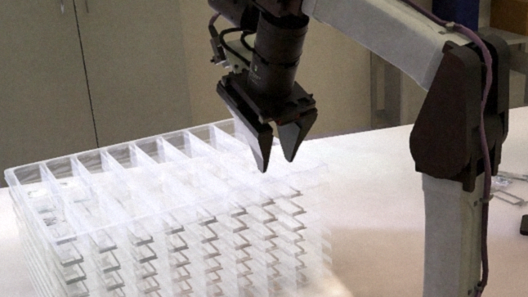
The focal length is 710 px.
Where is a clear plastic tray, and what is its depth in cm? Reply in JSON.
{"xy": [125, 198], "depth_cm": 110.2}
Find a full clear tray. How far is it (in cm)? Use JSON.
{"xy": [96, 254], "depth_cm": 93.4}
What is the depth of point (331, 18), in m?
0.740
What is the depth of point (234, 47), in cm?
90.5
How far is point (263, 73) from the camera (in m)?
0.836
